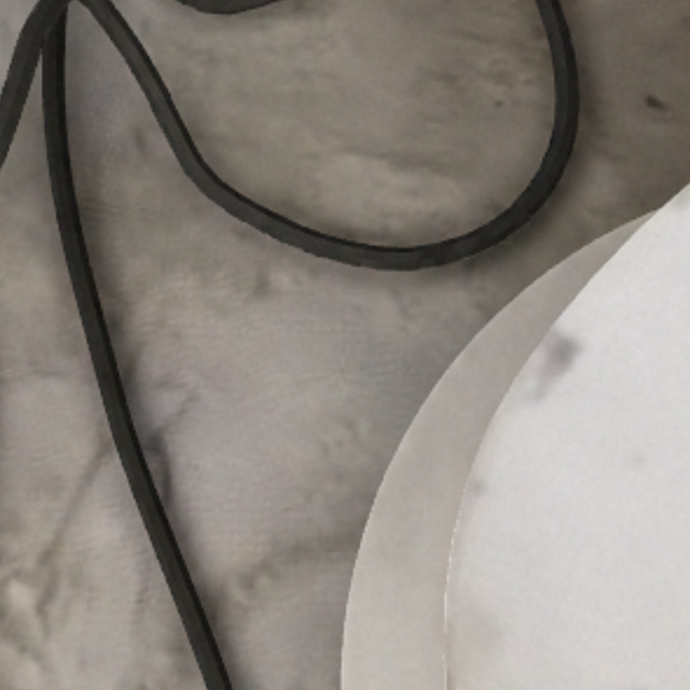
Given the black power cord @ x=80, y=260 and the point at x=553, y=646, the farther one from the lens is the black power cord @ x=80, y=260.
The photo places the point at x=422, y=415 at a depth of 43 cm.
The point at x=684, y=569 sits 35 cm from the camera.
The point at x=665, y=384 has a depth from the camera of 36 cm.
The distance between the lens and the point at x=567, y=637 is 35 cm.
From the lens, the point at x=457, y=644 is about 35 cm away.
